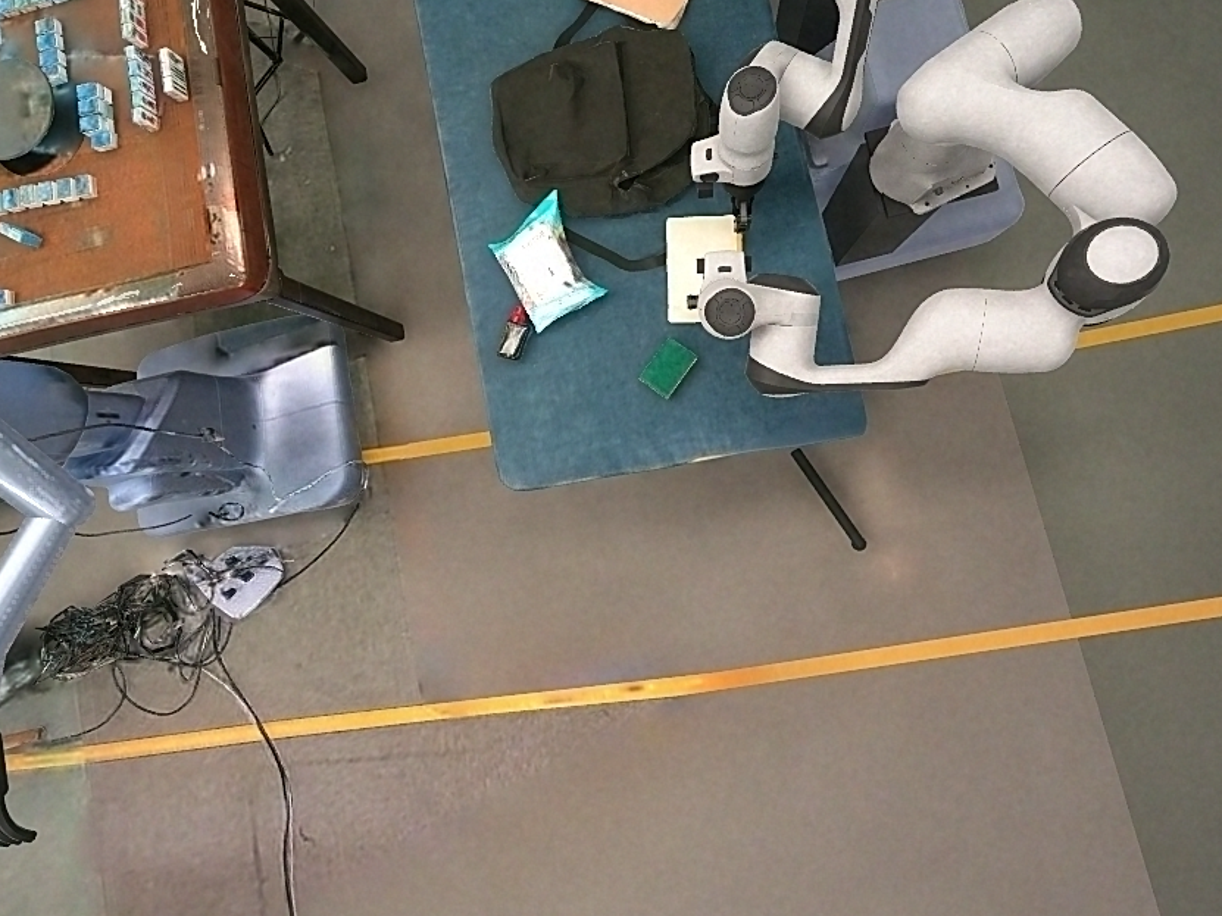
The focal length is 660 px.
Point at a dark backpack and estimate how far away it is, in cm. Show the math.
Pixel: (591, 149)
Edges: (516, 193), (690, 50)
Size in pixels = √((690 − 516)² + (193 − 50)²) = 225 px
Physical size ≈ 42.8 cm
Depth = focal length × physical size / size in pixels = 660 × 42.8 / 225 = 125.5 cm
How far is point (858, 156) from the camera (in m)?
1.30
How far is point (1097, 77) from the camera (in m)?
1.98
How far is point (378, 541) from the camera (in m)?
2.15
